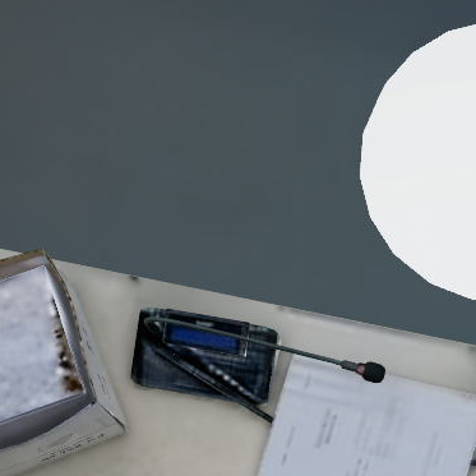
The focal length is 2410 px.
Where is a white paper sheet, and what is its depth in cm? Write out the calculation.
Pixel: (363, 446)
Endpoints: (274, 415), (468, 469)
Apparent size = sqrt((468 - 274)^2 + (469 - 415)^2) = 201 px
Physical size: about 29.4 cm
Depth = focal length * physical size / apparent size = 2410 * 29.4 / 201 = 352.5 cm
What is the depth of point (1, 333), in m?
3.367
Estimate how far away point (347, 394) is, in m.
3.538
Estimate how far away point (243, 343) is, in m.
3.514
